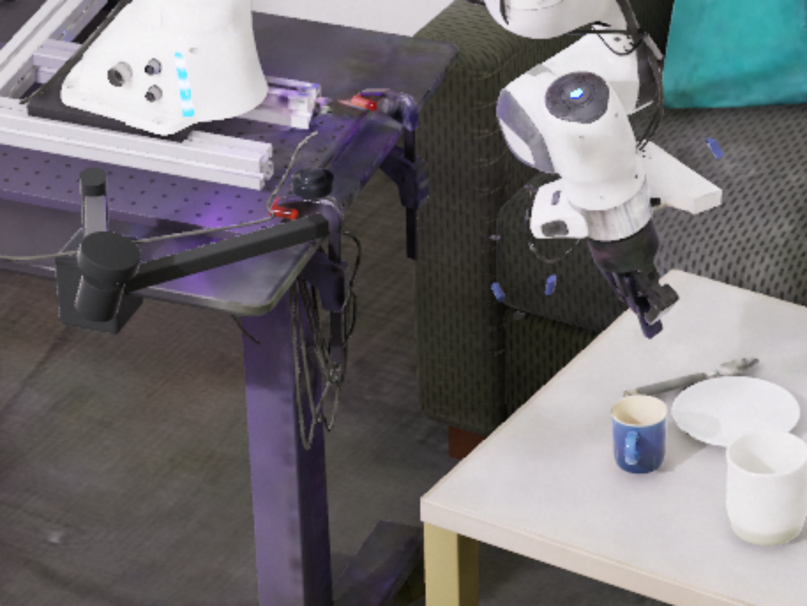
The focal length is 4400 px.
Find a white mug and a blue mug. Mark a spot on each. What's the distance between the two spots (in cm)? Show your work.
White mug: pixel (761, 481), depth: about 461.0 cm
Blue mug: pixel (634, 414), depth: about 480.9 cm
Difference in the image plane: about 13.3 cm
Depth difference = 480.9 - 461.0 = 19.9 cm
Distance = sqrt(difference in the image plane^2 + depth difference^2) = sqrt(13.3^2 + 19.9^2) = 23.9 cm
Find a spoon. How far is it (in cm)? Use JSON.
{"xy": [670, 386], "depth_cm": 492.3}
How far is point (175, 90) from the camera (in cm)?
472.9
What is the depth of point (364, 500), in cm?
556.7
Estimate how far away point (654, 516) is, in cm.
472.2
